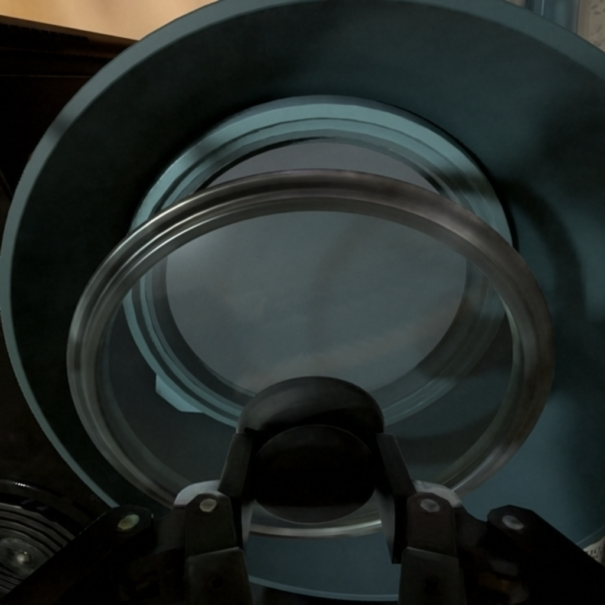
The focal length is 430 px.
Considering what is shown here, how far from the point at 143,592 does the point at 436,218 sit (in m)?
0.126

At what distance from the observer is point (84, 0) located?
3.252 feet

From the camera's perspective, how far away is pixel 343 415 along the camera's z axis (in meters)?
0.150

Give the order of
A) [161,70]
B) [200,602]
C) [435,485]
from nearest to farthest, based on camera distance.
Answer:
[200,602], [435,485], [161,70]

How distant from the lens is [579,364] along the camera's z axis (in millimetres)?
227

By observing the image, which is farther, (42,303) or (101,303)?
(42,303)

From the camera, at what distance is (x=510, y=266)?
14.1 cm

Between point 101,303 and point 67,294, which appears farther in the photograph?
point 67,294

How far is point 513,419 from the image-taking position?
17.8 centimetres

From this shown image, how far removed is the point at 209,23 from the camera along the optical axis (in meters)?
0.128

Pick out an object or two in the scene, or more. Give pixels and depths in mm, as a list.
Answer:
- clear glass lid (439, 327): 146 mm

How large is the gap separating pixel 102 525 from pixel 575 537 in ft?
0.724

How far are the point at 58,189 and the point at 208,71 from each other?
0.075 m

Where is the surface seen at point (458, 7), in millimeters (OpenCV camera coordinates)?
(43, -81, 120)

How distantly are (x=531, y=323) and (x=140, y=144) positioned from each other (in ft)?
0.567

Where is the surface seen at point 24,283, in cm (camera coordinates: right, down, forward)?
(-12.0, -0.8, 18.7)

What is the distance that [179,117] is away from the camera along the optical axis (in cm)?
18.7

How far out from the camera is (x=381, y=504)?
0.448 feet
